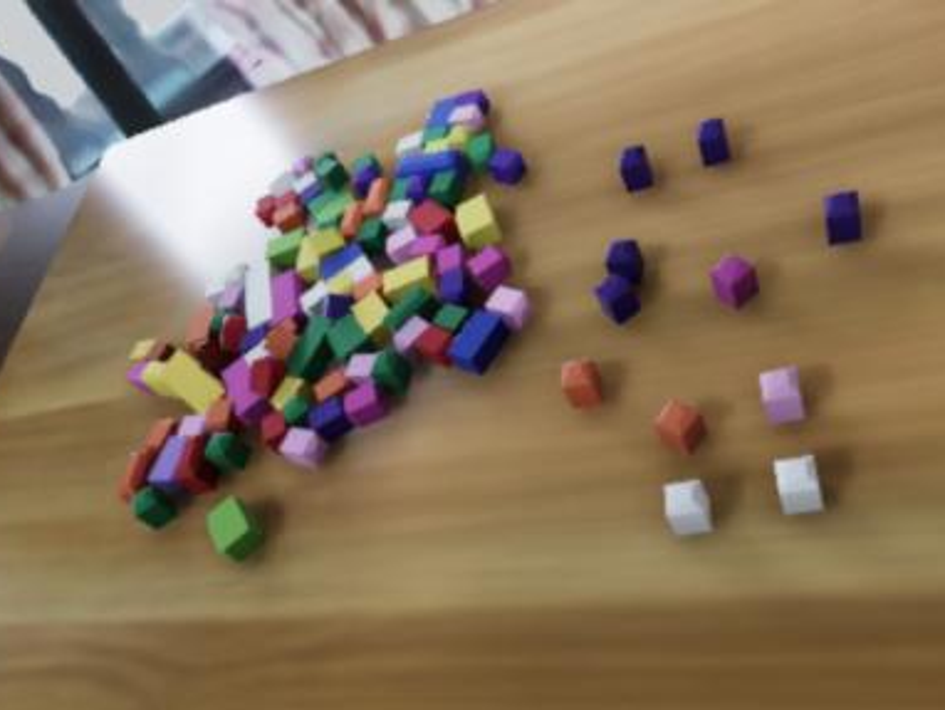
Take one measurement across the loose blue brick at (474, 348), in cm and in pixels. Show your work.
Actual size: about 1.8 cm
Edge pixels: (461, 368), (497, 316)
Apparent size = sqrt((497 - 461)^2 + (368 - 316)^2) = 63 px
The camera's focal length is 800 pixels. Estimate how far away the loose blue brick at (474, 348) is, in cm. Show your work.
Distance = focal length * actual size / apparent size = 800 * 1.8 / 63 = 22.9 cm
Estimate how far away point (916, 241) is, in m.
0.199
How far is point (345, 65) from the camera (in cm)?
37.3
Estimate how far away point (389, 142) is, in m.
0.322
